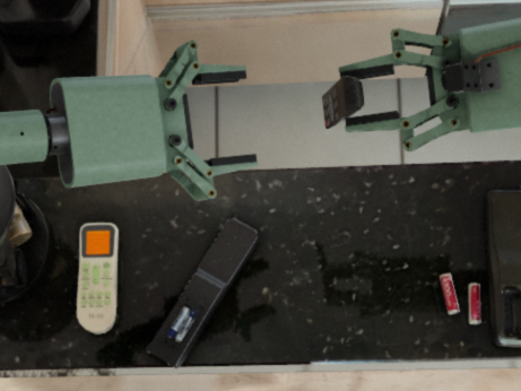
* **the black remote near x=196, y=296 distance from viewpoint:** 4.4 feet
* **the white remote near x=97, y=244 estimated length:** 0.5 feet
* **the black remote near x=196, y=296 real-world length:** 0.7 feet
